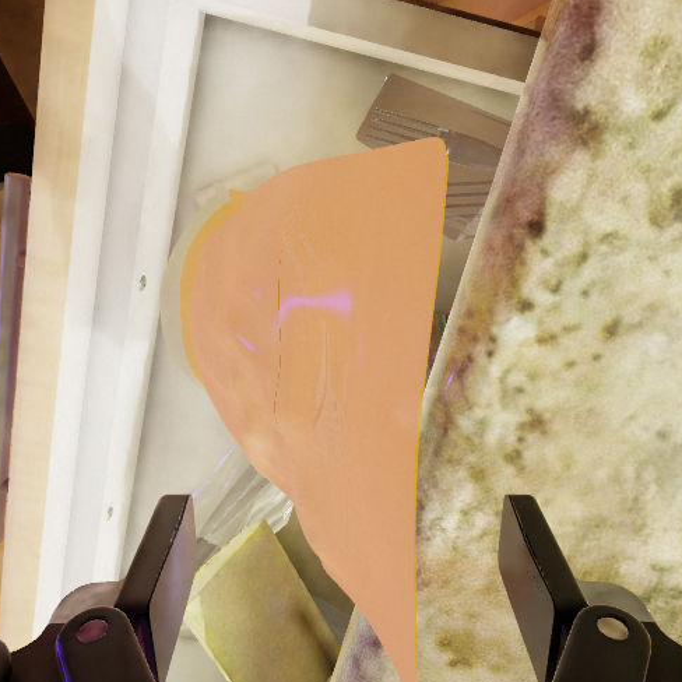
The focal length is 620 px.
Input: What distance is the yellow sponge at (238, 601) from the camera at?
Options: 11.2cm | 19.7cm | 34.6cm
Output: 34.6cm
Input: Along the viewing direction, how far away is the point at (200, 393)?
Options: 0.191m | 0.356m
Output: 0.356m
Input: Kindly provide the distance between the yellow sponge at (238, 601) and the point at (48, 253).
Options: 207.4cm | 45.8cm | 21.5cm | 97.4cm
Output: 21.5cm
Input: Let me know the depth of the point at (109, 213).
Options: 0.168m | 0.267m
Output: 0.267m
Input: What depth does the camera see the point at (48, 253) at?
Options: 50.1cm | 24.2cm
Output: 24.2cm
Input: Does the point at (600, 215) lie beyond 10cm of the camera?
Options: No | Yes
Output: Yes
